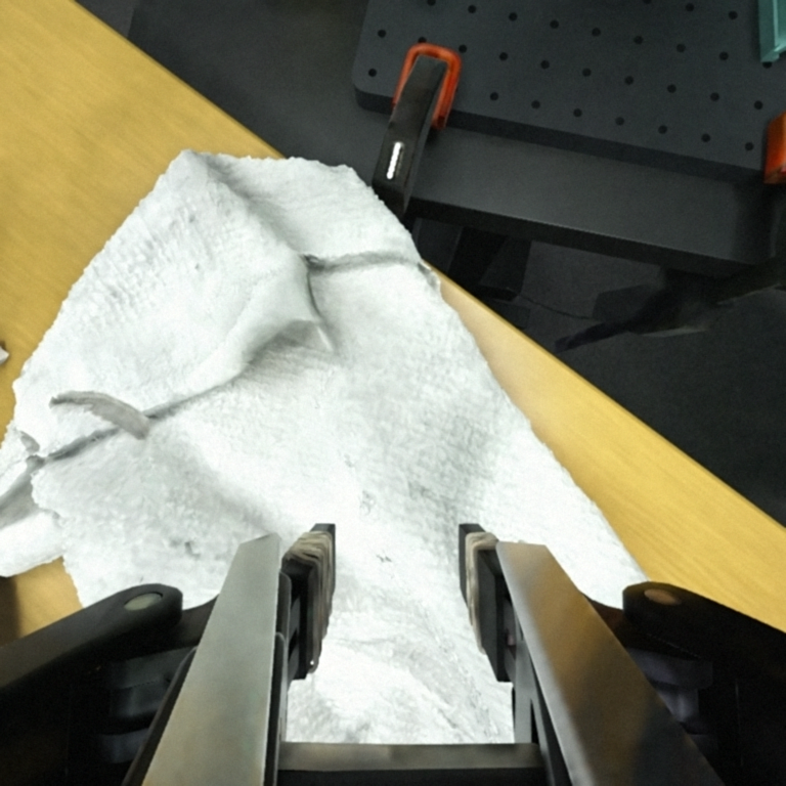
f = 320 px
Do I correct left or right to get aligned with point (469, 708)? Right
Say which of point (394, 47) and point (378, 210) is closer to the gripper's fingertips. Point (378, 210)
Quick check: fingertips to point (469, 708), along the approach axis, how far? (in meters) 0.035 metres
In the wrist cam view, is point (469, 708) up or down from where the gripper points, and by how much? (in meters) Down 0.081 metres
